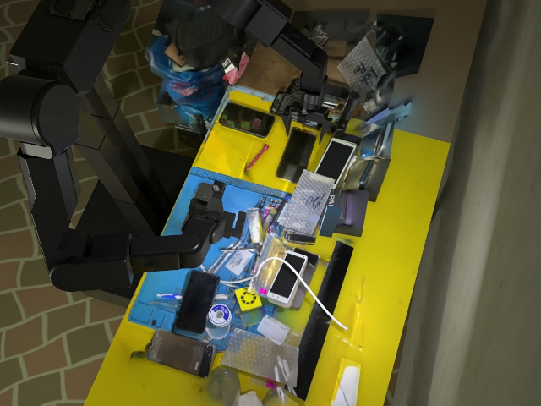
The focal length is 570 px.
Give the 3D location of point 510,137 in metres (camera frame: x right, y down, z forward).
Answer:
(0.499, -0.136, 1.179)

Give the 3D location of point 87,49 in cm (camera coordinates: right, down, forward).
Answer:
(-34.9, -29.2, 108.2)

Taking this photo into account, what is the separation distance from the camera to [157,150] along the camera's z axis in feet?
7.486

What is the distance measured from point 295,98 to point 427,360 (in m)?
0.847

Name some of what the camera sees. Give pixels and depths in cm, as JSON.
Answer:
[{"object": "bubble wrap bag", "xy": [306, 219], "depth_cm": 151.8}, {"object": "bubble wrap sheet", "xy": [276, 361], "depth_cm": 141.5}, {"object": "white card", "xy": [267, 323], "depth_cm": 146.7}, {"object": "long black bar", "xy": [306, 348], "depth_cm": 142.2}]

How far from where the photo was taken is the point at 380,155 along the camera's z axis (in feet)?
5.224

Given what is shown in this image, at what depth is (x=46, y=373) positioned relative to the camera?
2.185m

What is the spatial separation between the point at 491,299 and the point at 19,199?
2.123 meters

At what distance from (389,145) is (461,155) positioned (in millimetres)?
354

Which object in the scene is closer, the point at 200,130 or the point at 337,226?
the point at 337,226

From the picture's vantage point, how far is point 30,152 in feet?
3.487

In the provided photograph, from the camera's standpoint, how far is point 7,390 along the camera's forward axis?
2.167 m

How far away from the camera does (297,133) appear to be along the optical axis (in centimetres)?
169.2

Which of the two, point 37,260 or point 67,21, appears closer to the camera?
point 67,21

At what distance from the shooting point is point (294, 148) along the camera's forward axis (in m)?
1.671

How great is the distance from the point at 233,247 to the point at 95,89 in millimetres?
541

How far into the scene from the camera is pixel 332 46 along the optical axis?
5.995 feet

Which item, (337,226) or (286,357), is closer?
(286,357)
